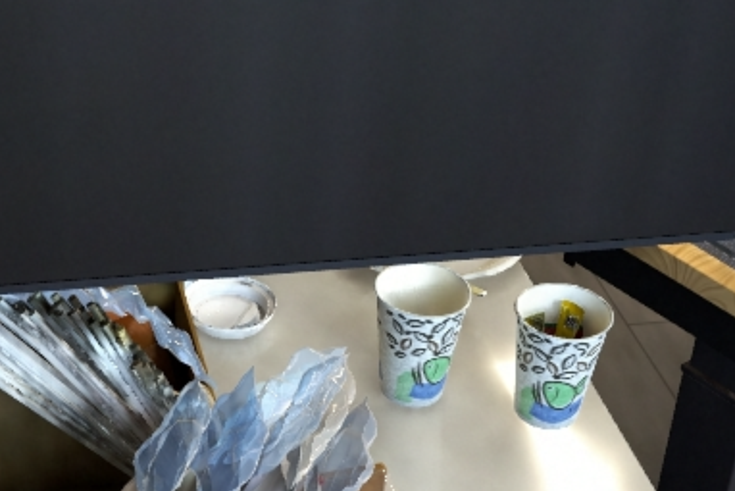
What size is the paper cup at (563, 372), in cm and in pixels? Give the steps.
Physical size ≈ 13.3 cm
Opposite edges: (563, 283), (563, 429)
Size in pixels = 429 - 283 = 146 px
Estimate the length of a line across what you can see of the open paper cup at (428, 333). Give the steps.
Physical size ≈ 7.3 cm
Opposite edges: (379, 337), (459, 332)
Size in pixels = √((459 - 379)² + (337 - 332)²) = 80 px
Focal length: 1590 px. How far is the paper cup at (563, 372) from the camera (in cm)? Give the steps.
Distance from the camera = focal length × physical size / size in pixels = 1590 × 13.3 / 146 = 144.8 cm
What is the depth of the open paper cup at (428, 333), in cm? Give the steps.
Distance from the camera = focal length × physical size / size in pixels = 1590 × 7.3 / 80 = 145.1 cm
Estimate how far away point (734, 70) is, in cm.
57.3
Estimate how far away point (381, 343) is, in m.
1.456
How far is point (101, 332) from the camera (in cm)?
86.5
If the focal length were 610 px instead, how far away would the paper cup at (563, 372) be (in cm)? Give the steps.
Distance from the camera = focal length × physical size / size in pixels = 610 × 13.3 / 146 = 55.6 cm
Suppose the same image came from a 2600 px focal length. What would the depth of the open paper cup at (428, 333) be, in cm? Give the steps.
Distance from the camera = focal length × physical size / size in pixels = 2600 × 7.3 / 80 = 237.2 cm
